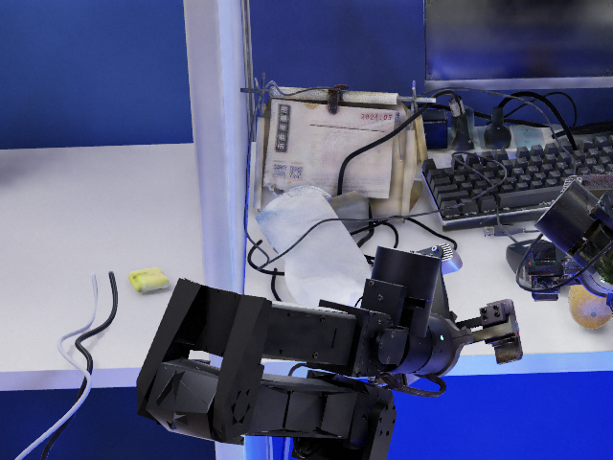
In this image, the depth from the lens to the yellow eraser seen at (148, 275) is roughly 2.22 m.
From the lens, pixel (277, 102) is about 2.36 m away.
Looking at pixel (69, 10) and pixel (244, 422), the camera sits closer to pixel (244, 422).
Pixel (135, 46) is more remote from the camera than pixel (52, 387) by 0.47 m.
